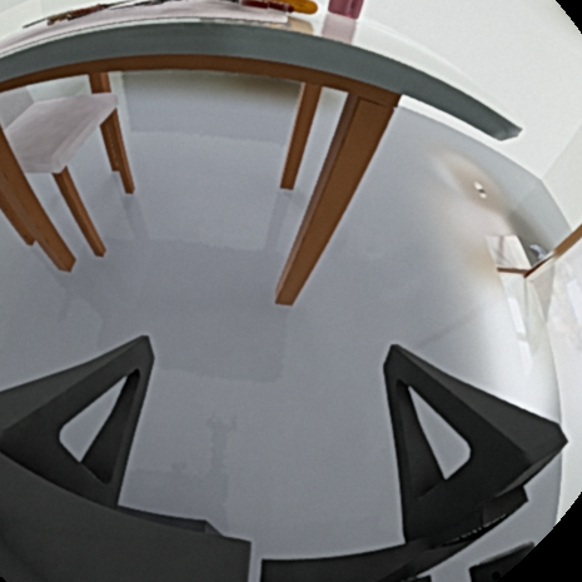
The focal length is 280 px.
From where this photo was taken, how far away is pixel (342, 184), in centimeters? -> About 44.7 centimeters from the camera.
Let me check the distance from pixel (393, 418) to pixel (139, 412). [centimeters] -> Around 10.0 centimeters, point to point.
Guess how far pixel (109, 386) is from the lens. [centimeters] -> Roughly 7.2 centimeters.
Out of pixel (30, 481) and pixel (285, 1), which is closer in? -> Should be pixel (30, 481).
please estimate depth for pixel (391, 369)
[centimeters] -> It's about 10.7 centimeters away.
Please give distance of pixel (391, 369) from pixel (285, 1). [centimeters] -> Somewhere around 36.4 centimeters.
